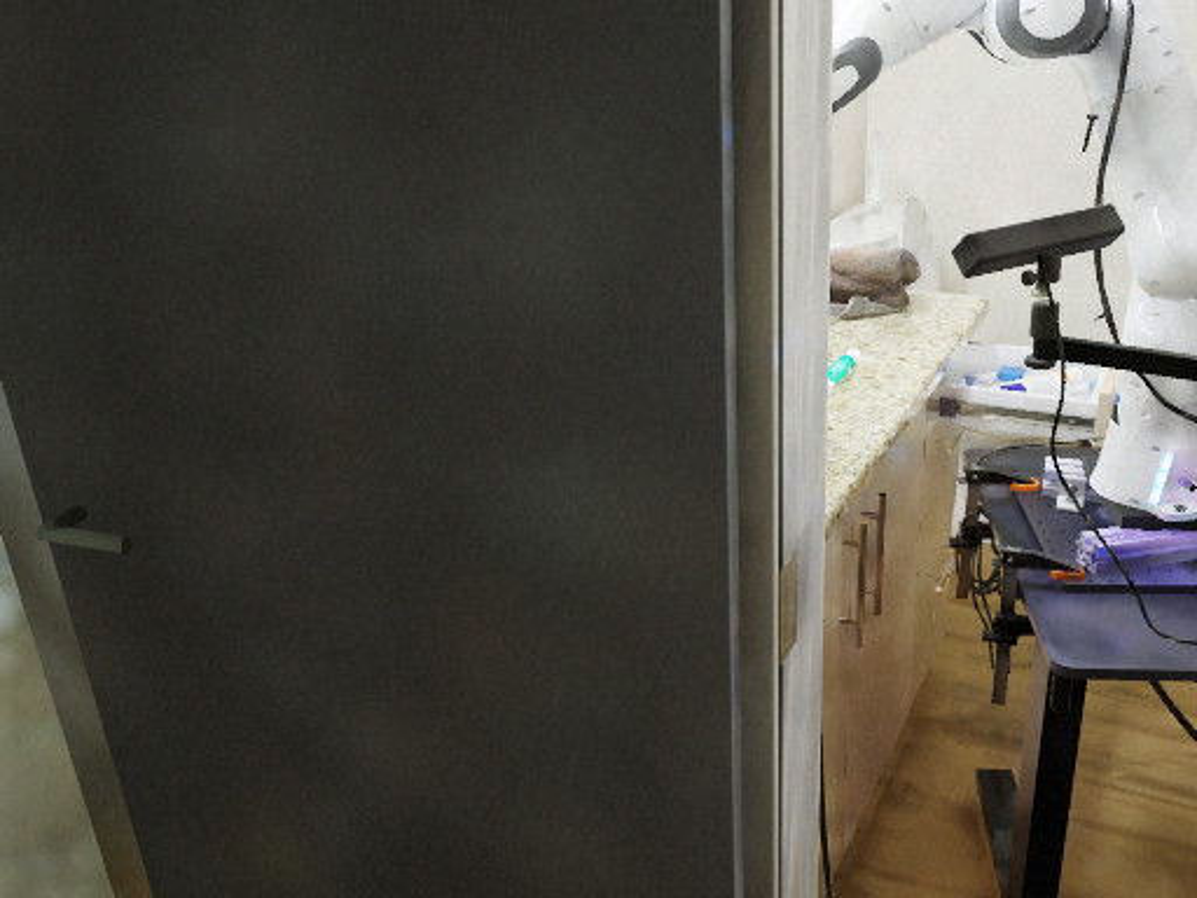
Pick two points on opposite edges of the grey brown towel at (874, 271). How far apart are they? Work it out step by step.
Physical size ≈ 12.5 cm
Endpoints: (874, 247), (874, 317)
Apparent size = 317 − 247 = 70 px
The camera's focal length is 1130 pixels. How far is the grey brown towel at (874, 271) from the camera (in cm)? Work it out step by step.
Distance from the camera = focal length × physical size / apparent size = 1130 × 12.5 / 70 = 201.8 cm
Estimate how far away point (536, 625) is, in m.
1.100
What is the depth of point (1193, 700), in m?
2.318
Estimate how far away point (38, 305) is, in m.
1.162
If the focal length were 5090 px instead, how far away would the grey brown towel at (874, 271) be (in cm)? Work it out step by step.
Distance from the camera = focal length × physical size / apparent size = 5090 × 12.5 / 70 = 908.9 cm
